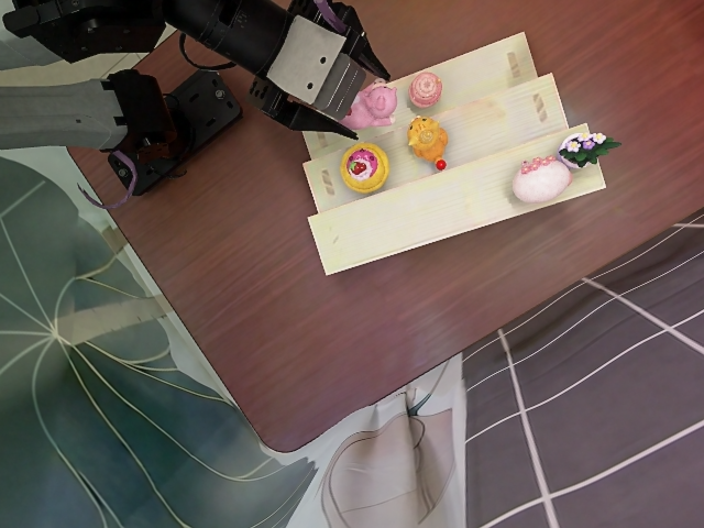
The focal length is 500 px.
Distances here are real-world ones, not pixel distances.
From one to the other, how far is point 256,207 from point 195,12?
371 millimetres

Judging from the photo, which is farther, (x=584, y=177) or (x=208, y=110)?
(x=208, y=110)

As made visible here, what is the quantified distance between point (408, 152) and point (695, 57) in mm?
378

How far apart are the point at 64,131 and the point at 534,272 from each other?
571 millimetres

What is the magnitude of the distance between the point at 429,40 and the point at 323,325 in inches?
16.23

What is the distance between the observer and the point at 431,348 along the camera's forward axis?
69.9 centimetres

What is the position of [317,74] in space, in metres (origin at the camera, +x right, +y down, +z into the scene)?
(-0.025, -0.136, 0.359)

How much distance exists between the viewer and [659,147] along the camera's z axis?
0.63 metres

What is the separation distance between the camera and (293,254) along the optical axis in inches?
28.24

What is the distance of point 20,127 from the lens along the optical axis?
46.0cm

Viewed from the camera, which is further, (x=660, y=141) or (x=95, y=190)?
(x=95, y=190)

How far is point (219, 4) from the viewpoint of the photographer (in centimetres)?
36.4

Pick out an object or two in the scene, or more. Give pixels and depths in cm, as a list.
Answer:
- tall pink toy [421, 87]: 55.3 cm
- yellow toy [359, 176]: 53.2 cm

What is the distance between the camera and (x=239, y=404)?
0.75 meters

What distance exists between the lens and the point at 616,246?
647 millimetres

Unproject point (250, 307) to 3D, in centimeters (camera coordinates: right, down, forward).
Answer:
(-14.9, 6.4, 73.6)

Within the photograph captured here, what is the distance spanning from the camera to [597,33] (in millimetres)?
625

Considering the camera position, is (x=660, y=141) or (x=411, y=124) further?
(x=660, y=141)
